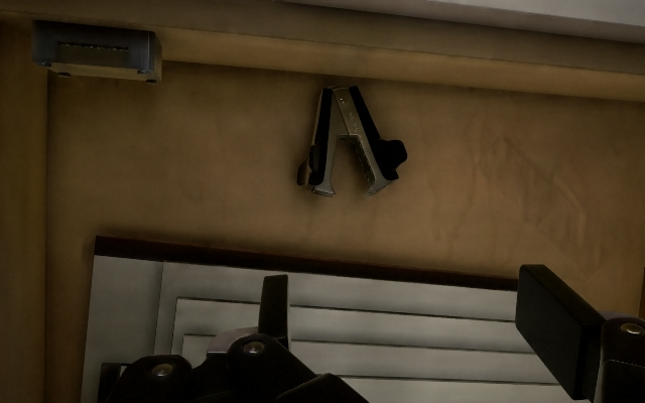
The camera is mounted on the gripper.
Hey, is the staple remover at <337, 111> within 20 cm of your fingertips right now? yes
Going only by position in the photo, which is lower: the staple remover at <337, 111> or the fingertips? The fingertips are lower in the photo.
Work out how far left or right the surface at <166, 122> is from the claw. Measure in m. Approximately 0.094 m to the left.
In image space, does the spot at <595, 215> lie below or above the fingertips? In the shot, the spot at <595, 215> is above the fingertips.
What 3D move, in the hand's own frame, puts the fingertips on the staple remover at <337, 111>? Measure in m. You'd move 0.011 m to the left, 0.040 m up and 0.113 m forward.
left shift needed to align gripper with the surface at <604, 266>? no
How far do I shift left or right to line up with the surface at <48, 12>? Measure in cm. Best guess: 11.0 cm to the left.
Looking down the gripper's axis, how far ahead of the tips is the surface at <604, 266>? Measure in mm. About 134 mm along the axis.
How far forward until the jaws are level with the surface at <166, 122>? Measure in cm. 11.3 cm.
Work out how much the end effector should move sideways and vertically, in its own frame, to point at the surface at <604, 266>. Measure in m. The in-plane displacement from the gripper axis to the surface at <604, 266> amounts to 0.152 m to the right and 0.056 m down.
